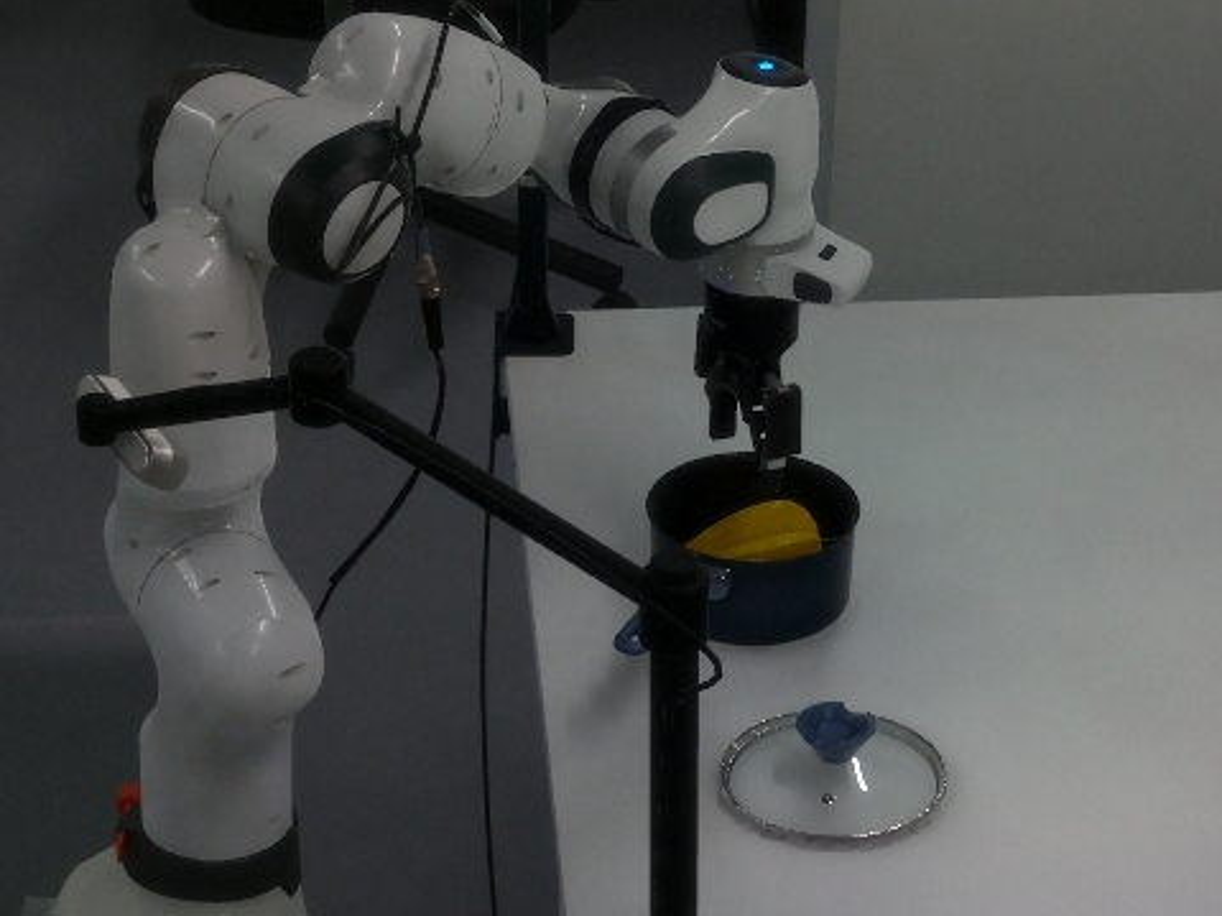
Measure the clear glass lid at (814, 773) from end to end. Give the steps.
Physical size ~ 17.3 cm
Endpoints: (719, 773), (946, 773)
Apparent size = 946 - 719 = 227 px
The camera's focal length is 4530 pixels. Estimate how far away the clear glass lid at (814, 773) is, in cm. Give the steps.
Depth = focal length * physical size / apparent size = 4530 * 17.3 / 227 = 345.2 cm
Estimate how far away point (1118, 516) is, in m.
3.801
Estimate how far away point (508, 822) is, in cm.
470.2
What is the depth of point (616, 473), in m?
3.838
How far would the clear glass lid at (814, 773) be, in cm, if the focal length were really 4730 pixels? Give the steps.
Depth = focal length * physical size / apparent size = 4730 * 17.3 / 227 = 360.5 cm
